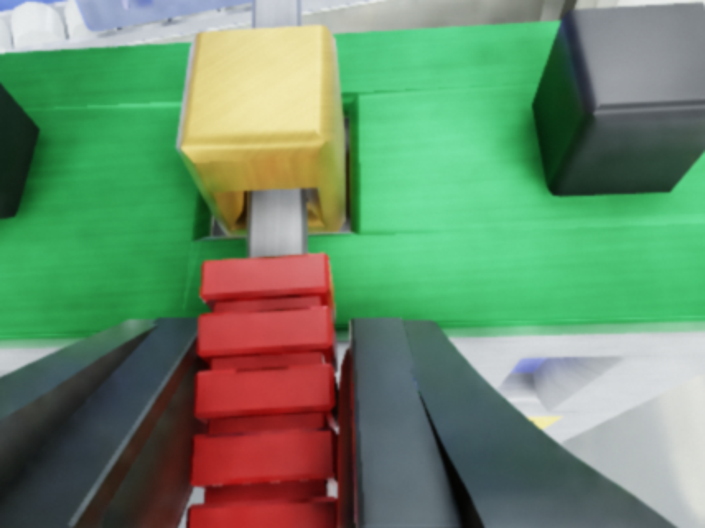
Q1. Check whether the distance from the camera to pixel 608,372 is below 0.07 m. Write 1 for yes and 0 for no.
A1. 0

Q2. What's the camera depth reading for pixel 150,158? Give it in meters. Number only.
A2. 0.107

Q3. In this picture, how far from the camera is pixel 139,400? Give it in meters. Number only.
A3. 0.060

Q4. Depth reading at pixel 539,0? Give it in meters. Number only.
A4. 0.350

